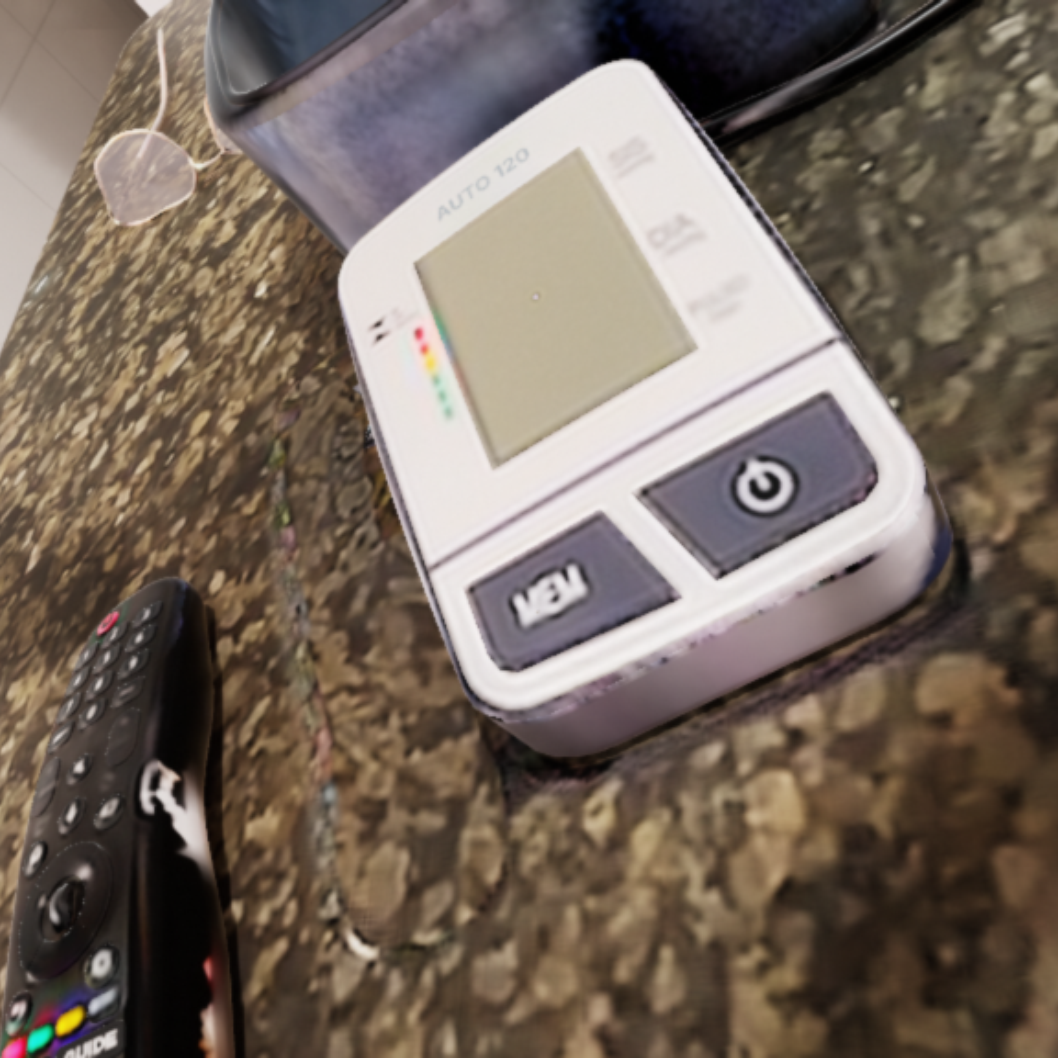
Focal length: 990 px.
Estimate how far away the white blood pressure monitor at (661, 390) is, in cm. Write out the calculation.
True size ≈ 9.1 cm
Edges: (409, 546), (820, 294)
Apparent size = √((820 − 409)² + (546 − 294)²) = 482 px
Distance from the camera = focal length × true size / apparent size = 990 × 9.1 / 482 = 18.7 cm
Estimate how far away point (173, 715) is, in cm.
23.9
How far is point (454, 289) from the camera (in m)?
0.22
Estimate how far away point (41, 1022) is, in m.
0.20
